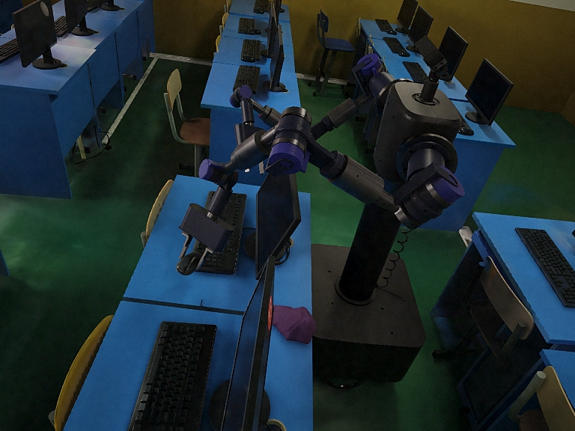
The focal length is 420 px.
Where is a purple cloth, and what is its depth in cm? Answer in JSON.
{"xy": [290, 320], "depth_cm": 127.4}
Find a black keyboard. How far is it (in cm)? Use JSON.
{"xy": [184, 345], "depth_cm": 118.4}
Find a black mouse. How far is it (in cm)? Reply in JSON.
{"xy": [190, 261], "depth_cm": 133.0}
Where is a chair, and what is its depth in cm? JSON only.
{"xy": [502, 295], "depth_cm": 166.2}
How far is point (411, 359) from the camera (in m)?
1.811
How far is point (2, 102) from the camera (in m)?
2.330
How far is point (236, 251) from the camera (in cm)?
150.9
